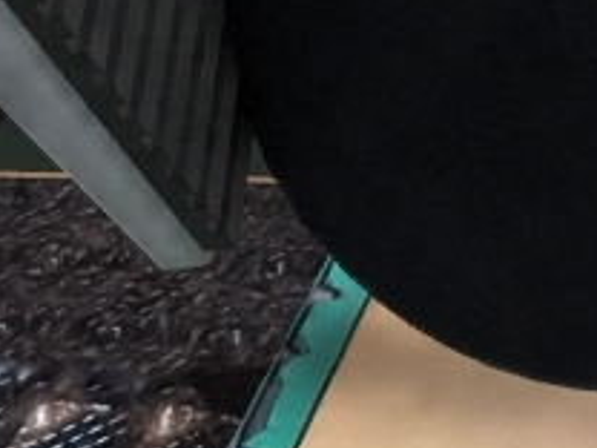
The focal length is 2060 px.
How far away from the viewer does the spot at x=561, y=35 sit? Answer in cm. ~15.9 centimetres
Is the spot at x=231, y=236 less than 40 centimetres away from where the picture was taken? Yes
How far is the spot at x=231, y=236 located from the spot at x=136, y=354? Answer in cm. ~104.8 centimetres
For this image, is the spot at x=532, y=119 less than 30 centimetres away from the camera? Yes
Compute the depth of the spot at x=566, y=58 in camera coordinates. Answer in cm. ~15.9 centimetres
